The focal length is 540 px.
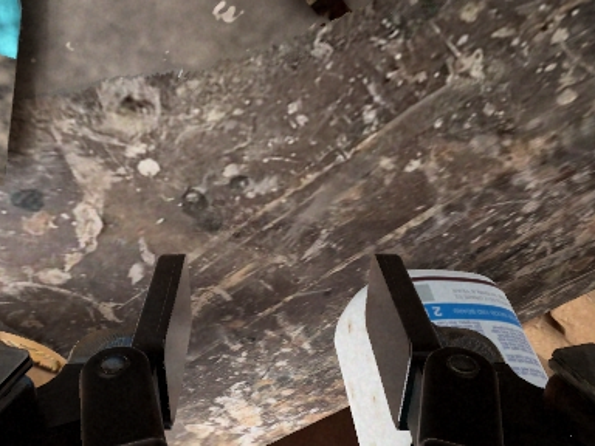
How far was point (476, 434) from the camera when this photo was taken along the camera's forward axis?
0.269 ft

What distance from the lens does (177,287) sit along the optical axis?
4.59 inches

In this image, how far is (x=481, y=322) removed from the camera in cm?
36.3

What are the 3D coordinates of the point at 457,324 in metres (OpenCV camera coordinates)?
(0.102, 0.065, 0.356)

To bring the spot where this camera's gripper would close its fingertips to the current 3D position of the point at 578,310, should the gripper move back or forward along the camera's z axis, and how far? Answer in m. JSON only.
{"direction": "forward", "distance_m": 0.709}

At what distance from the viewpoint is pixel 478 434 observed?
0.082 m

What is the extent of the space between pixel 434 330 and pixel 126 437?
61mm

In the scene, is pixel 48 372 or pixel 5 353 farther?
pixel 48 372

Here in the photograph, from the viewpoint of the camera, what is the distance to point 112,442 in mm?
77

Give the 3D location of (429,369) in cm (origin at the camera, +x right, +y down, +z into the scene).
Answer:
(2.2, 2.5, 9.5)

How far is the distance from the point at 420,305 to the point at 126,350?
0.196 feet

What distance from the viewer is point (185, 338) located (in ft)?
0.417

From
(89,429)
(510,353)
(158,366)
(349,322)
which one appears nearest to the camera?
(89,429)

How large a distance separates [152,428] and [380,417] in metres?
0.287

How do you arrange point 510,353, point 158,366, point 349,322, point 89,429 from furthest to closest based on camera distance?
1. point 349,322
2. point 510,353
3. point 158,366
4. point 89,429

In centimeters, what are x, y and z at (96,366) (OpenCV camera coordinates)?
(-3.4, 2.4, 9.0)

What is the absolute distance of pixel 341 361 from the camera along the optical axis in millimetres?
403

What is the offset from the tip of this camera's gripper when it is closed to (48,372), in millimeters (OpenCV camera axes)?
(-169, 90, 228)

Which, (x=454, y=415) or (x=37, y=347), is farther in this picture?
(x=37, y=347)

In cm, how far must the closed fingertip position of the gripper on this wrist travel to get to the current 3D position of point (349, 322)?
26.1

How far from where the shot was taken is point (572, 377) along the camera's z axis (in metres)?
0.092

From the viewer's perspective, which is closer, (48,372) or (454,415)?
(454,415)

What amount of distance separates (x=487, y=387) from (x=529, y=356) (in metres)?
0.299

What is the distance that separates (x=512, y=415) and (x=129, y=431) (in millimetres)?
62

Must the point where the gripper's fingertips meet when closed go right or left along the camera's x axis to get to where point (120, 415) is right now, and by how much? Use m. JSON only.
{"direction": "left", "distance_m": 0.022}

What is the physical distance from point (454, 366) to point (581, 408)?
0.063 ft

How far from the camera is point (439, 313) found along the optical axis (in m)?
0.359
